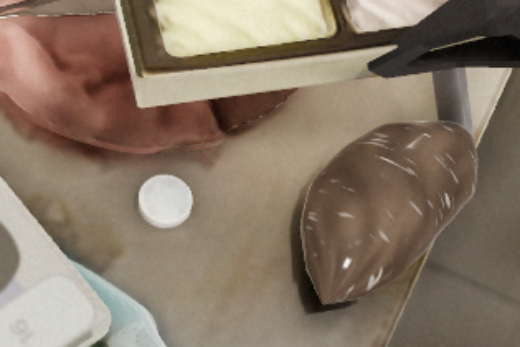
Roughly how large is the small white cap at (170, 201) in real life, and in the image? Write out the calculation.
True span ~ 2.6 cm
Edges: (137, 201), (192, 201)
Span in pixels = 192 - 137 = 55 px
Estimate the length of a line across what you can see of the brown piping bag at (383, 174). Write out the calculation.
True span ~ 5.7 cm
Edges: (351, 141), (439, 233)
Span in pixels = sqrt((439 - 351)**2 + (233 - 141)**2) = 127 px
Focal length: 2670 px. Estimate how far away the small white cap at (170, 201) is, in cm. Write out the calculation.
Distance = focal length * true span / span in pixels = 2670 * 2.6 / 55 = 126.2 cm
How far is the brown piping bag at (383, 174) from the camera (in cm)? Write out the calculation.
Distance = focal length * true span / span in pixels = 2670 * 5.7 / 127 = 119.8 cm
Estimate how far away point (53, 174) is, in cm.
122.8
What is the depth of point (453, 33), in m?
1.055
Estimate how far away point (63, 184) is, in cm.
122.6
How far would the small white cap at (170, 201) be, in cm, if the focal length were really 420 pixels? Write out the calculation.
Distance = focal length * true span / span in pixels = 420 * 2.6 / 55 = 19.9 cm
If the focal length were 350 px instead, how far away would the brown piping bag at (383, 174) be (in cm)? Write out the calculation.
Distance = focal length * true span / span in pixels = 350 * 5.7 / 127 = 15.7 cm
